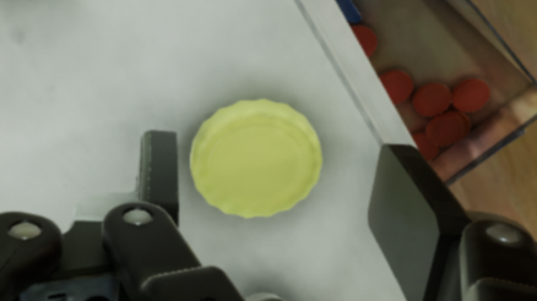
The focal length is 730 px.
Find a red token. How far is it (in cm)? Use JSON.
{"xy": [476, 96], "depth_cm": 64.4}
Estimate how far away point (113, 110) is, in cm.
17.8
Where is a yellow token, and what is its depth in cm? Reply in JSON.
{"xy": [253, 146], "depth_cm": 17.7}
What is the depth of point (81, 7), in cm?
16.4
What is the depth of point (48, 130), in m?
0.181
